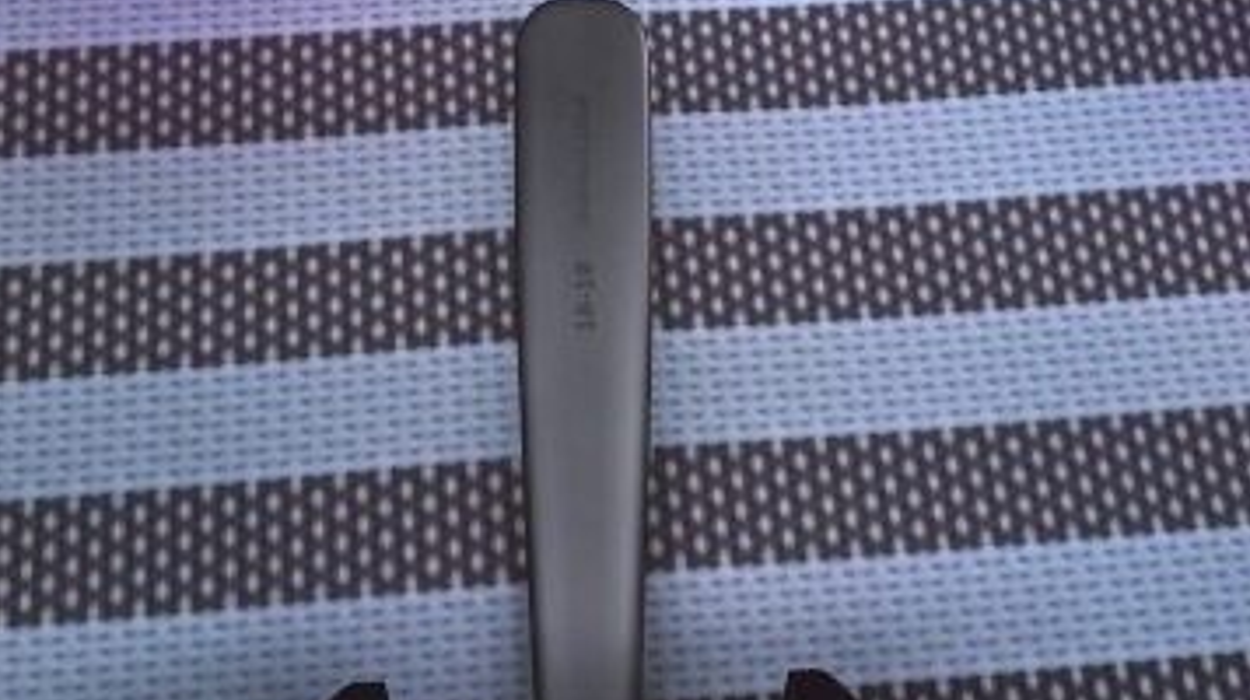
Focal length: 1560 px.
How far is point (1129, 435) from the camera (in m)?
0.143
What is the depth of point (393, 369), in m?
0.142
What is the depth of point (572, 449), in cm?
13.5
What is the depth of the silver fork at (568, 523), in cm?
13.0
